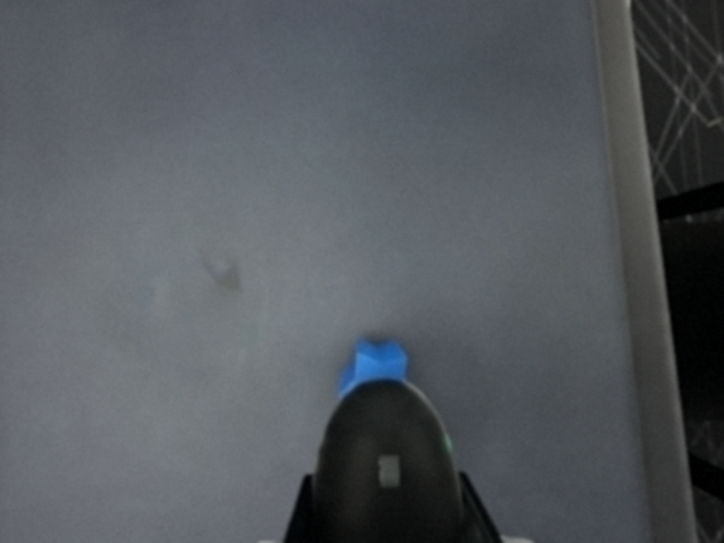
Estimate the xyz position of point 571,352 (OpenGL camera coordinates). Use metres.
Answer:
(0.154, -0.060, -0.192)

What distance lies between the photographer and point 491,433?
0.188 meters

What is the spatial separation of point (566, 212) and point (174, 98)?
12.26 inches

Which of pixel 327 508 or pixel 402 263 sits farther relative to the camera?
pixel 402 263

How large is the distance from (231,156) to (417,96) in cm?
15.0

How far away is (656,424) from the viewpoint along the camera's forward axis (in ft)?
0.594

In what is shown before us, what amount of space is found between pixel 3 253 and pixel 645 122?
1.663m

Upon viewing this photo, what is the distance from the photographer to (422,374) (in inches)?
7.49

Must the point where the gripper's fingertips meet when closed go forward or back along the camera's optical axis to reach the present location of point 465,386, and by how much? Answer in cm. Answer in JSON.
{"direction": "forward", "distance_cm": 7.3}

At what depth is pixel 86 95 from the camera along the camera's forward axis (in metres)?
0.201

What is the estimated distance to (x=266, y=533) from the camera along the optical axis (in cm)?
18.3

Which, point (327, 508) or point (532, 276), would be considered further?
point (532, 276)

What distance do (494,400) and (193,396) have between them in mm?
217

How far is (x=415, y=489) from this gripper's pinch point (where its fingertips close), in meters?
0.039

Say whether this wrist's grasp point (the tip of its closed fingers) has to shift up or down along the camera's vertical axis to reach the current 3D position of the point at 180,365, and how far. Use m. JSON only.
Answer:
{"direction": "up", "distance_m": 0.028}

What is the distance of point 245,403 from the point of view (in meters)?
0.188

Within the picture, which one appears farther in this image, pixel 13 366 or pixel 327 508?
pixel 13 366

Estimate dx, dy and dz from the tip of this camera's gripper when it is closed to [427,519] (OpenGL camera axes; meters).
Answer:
(0.012, 0.014, 0.030)

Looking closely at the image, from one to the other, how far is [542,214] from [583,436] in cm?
16.4

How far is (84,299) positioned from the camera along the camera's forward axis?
19.2 centimetres

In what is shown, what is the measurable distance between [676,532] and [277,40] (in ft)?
1.472

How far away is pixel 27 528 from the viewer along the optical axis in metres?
0.182

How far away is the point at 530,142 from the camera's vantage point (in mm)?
201

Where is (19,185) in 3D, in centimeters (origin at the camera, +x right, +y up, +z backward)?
(-25.7, 6.4, -19.7)

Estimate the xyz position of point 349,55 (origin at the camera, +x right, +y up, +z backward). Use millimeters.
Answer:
(-9, 168, -204)
